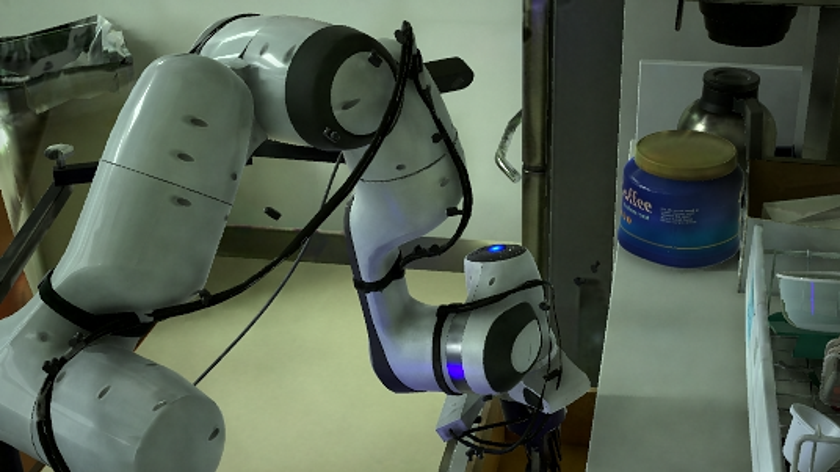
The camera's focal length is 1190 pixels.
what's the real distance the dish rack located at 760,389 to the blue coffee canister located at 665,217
Looks like 49 cm.
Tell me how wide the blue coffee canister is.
Best guess: 17 cm.
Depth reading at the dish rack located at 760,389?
That's 126 cm.
